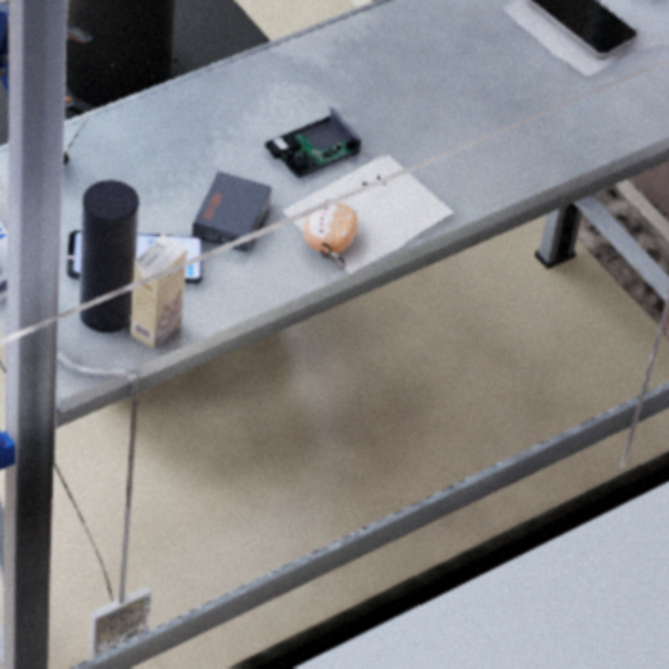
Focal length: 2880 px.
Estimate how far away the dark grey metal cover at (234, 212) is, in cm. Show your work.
Actual size ~ 7.5 cm
Endpoints: (205, 198), (258, 224)
Size in the image = sqrt((258 - 205)**2 + (224 - 198)**2) = 59 px
Depth = focal length * actual size / size in the image = 2880 * 7.5 / 59 = 366.1 cm
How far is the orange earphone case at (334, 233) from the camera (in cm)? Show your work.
Actual size ~ 6.1 cm
Endpoints: (304, 224), (351, 239)
Size in the image = sqrt((351 - 304)**2 + (239 - 224)**2) = 49 px
Depth = focal length * actual size / size in the image = 2880 * 6.1 / 49 = 358.5 cm
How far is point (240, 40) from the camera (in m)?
4.270
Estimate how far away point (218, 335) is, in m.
3.443
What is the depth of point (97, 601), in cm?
403.1
